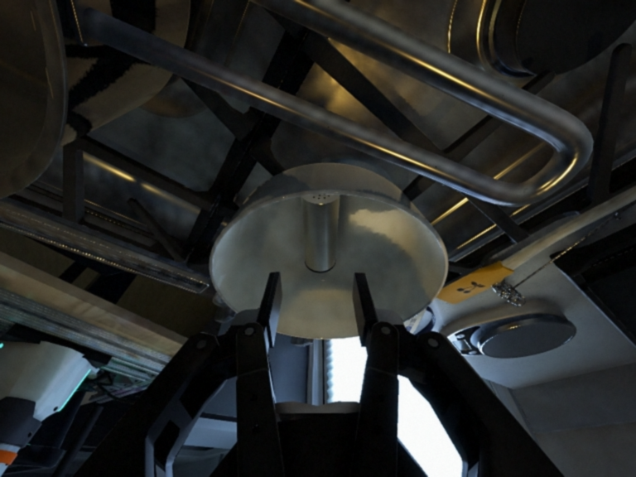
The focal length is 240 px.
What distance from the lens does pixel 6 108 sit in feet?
0.417

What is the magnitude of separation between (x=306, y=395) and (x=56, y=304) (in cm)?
142.3

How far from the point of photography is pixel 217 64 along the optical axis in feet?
0.209

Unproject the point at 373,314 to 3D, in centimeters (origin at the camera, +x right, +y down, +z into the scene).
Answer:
(2.7, 3.7, 11.4)

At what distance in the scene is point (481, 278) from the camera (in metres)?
0.328

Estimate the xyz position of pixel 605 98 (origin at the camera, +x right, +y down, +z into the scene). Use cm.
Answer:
(19.1, -9.3, 15.7)

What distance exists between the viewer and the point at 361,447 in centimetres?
6.7

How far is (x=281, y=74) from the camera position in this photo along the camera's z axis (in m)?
0.169

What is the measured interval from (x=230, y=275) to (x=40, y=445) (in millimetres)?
751

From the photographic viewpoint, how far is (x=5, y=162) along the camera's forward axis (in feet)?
0.316

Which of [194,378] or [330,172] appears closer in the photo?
[194,378]

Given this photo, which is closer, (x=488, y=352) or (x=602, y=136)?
(x=602, y=136)

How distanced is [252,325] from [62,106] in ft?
0.310

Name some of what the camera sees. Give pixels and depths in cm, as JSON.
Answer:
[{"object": "metal cylinder", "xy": [320, 207], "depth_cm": 17.2}, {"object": "silver kitchen scale", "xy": [536, 336], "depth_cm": 39.1}]

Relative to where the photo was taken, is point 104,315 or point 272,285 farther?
point 104,315

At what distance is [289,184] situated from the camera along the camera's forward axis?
14.0 cm

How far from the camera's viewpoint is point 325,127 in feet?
0.217

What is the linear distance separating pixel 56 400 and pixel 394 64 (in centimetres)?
73.3
